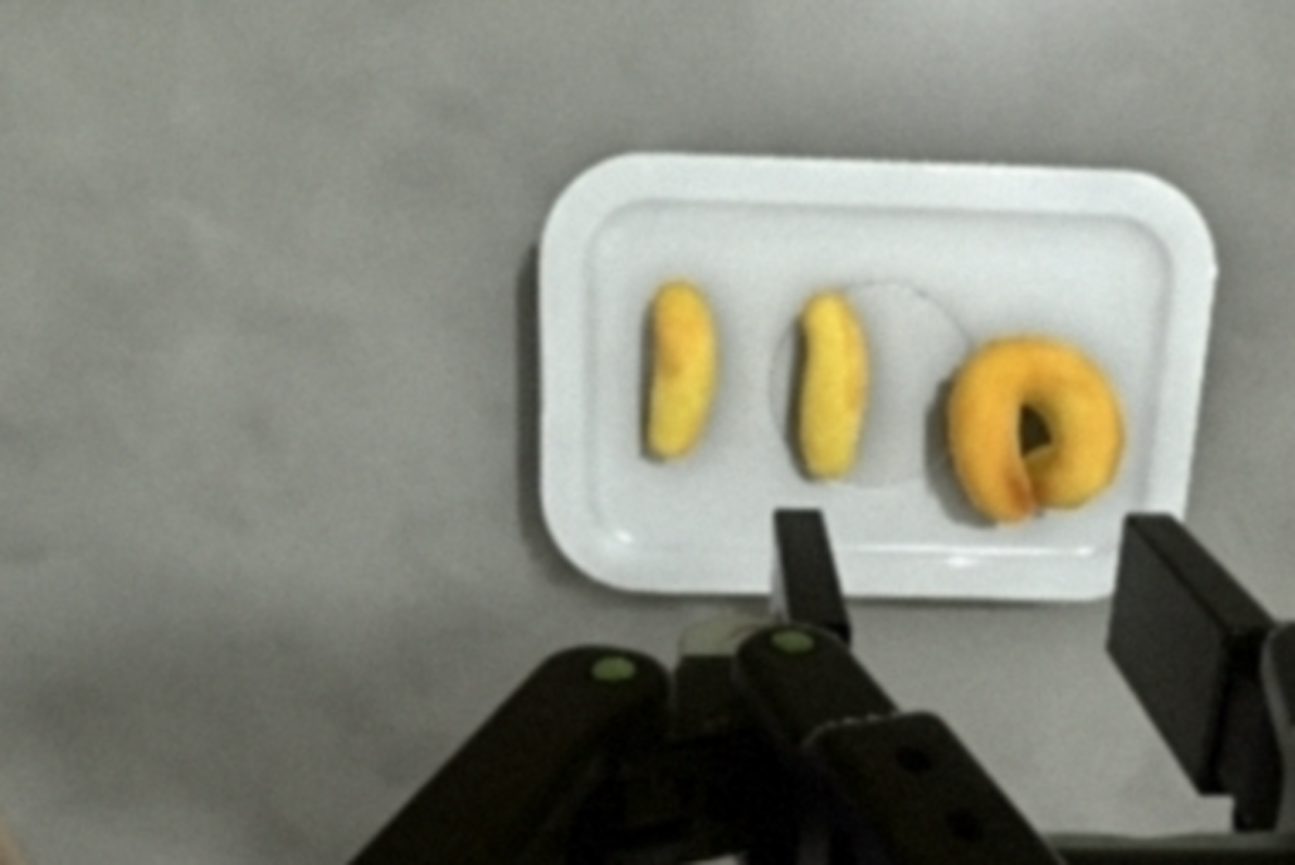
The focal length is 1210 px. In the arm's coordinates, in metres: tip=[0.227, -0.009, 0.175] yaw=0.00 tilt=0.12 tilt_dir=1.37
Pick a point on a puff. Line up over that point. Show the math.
Puff: at (686, 310)
Going straight down, the gripper lands at: (856, 409)
Offset right in the image ≈ -0.042 m
Offset up in the image ≈ 0.024 m
Image right, in the arm's axes = (cos(yaw), sin(yaw)) = (cos(0.00), sin(0.00)) = (1.000, 0.000)
Image up, in the arm's axes = (-sin(yaw), cos(yaw)) = (0.000, 1.000)
Move = offset right · image right + offset up · image up = -0.042 · (1.000, 0.000) + 0.024 · (0.000, 1.000) = (-0.042, 0.024) m
Target = tip + move = (0.227, -0.009) + (-0.042, 0.024) = (0.185, 0.015) m
Length of the move = √((-0.042)² + 0.024²) = 0.048 m
Lined up to begin with (within 0.02 m)? 0.048 ≥ 0.02, so no
